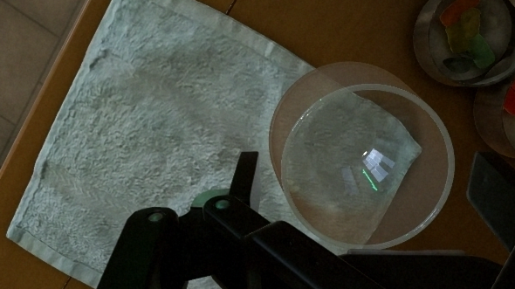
Question: Left/right offset of the yellow jelly sweet at (472, 14) with respect to the end effector (metres)? Answer in a sentence.
Answer: Laterally, the yellow jelly sweet at (472, 14) lies away from the gripper tips by 0.076 m right.

Question: How much must you move, and which ways, to put your fingers on the spot at (280, 86) (metres)? Answer in a sentence.
Answer: The move that takes the tool tip to the spot at (280, 86), in its own frame, is 0.038 m left, 0.006 m up and 0.098 m forward.

Question: alignment move for the orange jelly sweet at (449, 12) (metres)? Answer in a sentence.
Answer: The gripper is lined up with the orange jelly sweet at (449, 12) once it moves 0.065 m right and 0.052 m up.

Question: What's the distance between the gripper's fingertips and the stemless wine glass (metres)? Answer in a sentence.
Answer: Distance from the claw tips to the stemless wine glass is estimated at 0.088 m.

Question: find the forward offset of the yellow jelly sweet at (472, 14) from the fingertips along the gripper's axis
I need it in metres. Answer in a sentence.
Answer: The remaining forward travel before the fingers are even with the yellow jelly sweet at (472, 14) is 0.094 m.

Question: In the approach direction, what's the distance between the fingertips and the green jelly sweet at (484, 56) (metres)? Answer in a sentence.
Answer: The approach-axis offset between the TCP and the green jelly sweet at (484, 56) is 0.095 m.

Question: displacement to the spot at (72, 48), fingertip origin, gripper axes
I need it in metres. Answer in a sentence.
Answer: The gripper-frame move from the fingertips to the spot at (72, 48) is 0.180 m left, 0.028 m up and 0.110 m forward.

